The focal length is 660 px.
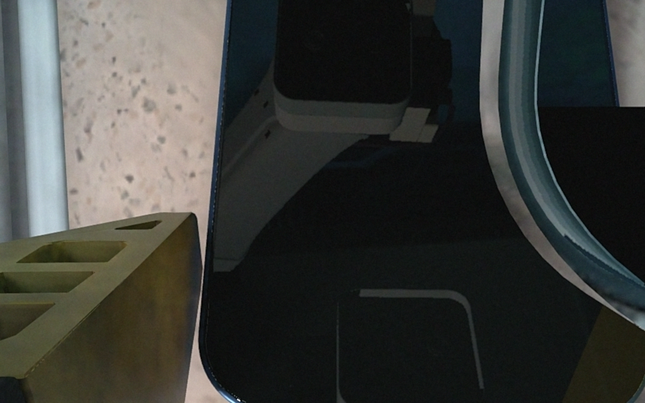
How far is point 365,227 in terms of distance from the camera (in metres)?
0.11

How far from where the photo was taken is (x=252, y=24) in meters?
0.12

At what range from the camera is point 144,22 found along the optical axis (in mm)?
167

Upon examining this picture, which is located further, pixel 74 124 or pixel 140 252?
pixel 74 124

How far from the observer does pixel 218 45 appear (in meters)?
0.17

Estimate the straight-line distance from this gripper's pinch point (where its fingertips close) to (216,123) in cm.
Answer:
4.1

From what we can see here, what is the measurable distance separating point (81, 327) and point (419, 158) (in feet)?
0.22

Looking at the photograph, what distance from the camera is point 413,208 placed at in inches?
4.31

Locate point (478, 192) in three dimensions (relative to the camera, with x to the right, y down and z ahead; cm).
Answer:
(2.6, -0.2, 11.1)

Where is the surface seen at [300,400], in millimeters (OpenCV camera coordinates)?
(-3, 30, 100)

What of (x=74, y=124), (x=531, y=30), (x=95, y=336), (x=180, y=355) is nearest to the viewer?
(x=531, y=30)

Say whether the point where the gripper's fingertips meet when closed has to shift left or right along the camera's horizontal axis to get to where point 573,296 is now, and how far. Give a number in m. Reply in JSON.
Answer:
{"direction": "right", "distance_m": 0.024}

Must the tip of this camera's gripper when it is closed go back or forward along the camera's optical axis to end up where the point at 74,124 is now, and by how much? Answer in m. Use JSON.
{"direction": "forward", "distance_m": 0.053}

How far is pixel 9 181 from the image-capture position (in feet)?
0.56

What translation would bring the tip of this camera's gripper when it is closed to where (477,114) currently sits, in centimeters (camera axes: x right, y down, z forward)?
(1.1, -2.2, 0.4)

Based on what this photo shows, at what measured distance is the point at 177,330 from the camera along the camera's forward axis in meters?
0.10

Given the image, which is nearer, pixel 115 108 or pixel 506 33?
pixel 506 33

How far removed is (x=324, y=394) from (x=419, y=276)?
0.078 feet

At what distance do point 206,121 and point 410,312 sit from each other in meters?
0.08

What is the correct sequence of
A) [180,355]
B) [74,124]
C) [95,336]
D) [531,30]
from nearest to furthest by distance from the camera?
[531,30]
[95,336]
[180,355]
[74,124]

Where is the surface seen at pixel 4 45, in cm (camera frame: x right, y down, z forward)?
(-8.5, -4.2, 17.6)

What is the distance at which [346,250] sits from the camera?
0.352 ft

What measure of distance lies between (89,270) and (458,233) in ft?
0.20

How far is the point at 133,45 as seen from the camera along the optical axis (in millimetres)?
166

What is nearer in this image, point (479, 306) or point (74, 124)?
point (479, 306)

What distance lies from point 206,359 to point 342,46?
0.196ft
